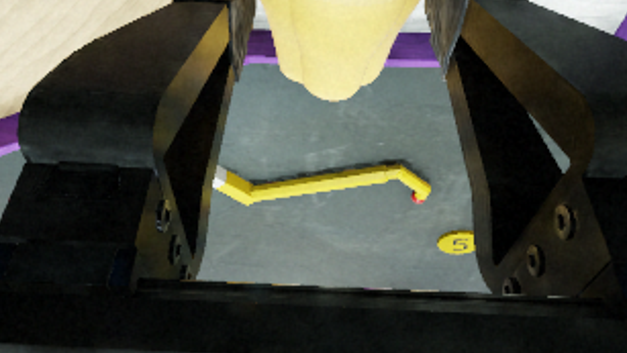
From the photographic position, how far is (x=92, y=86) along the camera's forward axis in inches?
2.97

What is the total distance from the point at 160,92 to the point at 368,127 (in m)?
0.175

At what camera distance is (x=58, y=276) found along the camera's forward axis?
0.068 m

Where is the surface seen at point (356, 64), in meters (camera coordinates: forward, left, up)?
(0.145, -0.011, 0.031)

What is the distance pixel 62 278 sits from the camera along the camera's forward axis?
0.068m

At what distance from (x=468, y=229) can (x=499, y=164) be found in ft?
0.711

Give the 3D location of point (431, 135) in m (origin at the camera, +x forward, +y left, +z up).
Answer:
(0.248, -0.052, 0.019)

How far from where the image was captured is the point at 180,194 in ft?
0.362

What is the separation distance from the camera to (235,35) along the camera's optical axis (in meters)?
0.119

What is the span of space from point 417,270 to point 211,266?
0.453 feet

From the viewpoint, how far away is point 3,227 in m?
0.069

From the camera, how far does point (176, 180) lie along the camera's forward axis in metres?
0.111

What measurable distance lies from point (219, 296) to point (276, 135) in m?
0.182

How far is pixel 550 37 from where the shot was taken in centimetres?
9.3
